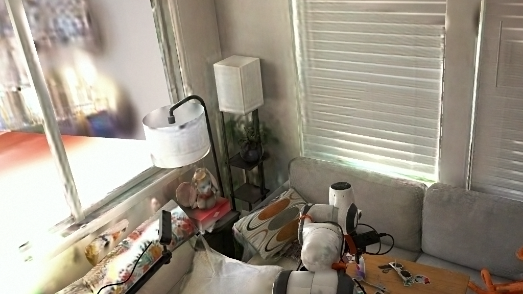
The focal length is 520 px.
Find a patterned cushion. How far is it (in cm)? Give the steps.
Position in the image: (281, 225)
Endpoints: (265, 204), (291, 242)
Size in pixels = sqrt((291 - 265)^2 + (242 - 204)^2) = 46 px
Real size ≈ 28.0 cm
Depth = focal length * real size / size in pixels = 520 * 28.0 / 46 = 316.5 cm
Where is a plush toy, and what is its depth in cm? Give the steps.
Position in the image: (207, 200)
Endpoints: (204, 172), (207, 210)
Size in pixels = sqrt((207 - 204)^2 + (210 - 172)^2) = 38 px
Real size ≈ 24.5 cm
Depth = focal length * real size / size in pixels = 520 * 24.5 / 38 = 335.3 cm
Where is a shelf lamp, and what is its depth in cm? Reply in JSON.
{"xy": [238, 97], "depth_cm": 330.2}
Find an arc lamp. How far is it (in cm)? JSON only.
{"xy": [172, 144], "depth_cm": 281.6}
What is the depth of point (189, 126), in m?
2.811
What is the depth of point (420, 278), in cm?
196.1
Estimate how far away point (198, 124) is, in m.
2.858
